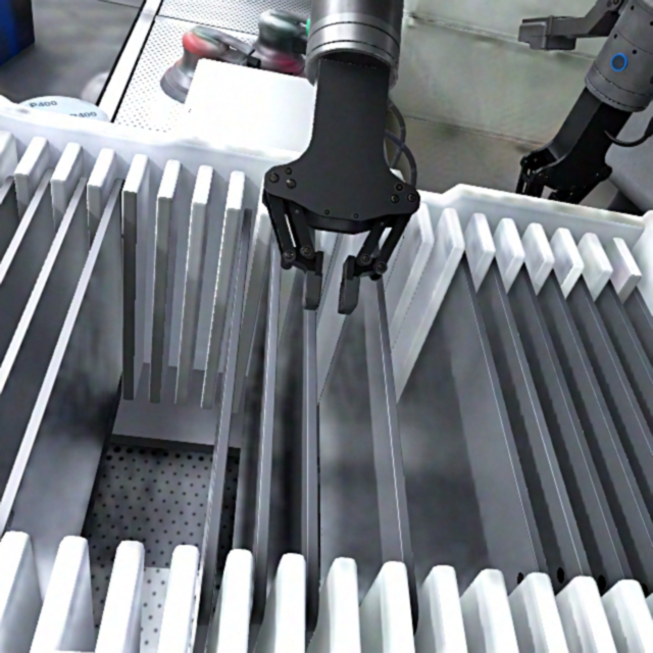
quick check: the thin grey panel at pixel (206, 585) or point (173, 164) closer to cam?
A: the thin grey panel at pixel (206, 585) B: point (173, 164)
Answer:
A
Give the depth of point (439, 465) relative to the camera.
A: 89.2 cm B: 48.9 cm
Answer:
B
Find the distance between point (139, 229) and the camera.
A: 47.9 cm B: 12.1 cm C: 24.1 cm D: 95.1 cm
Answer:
A
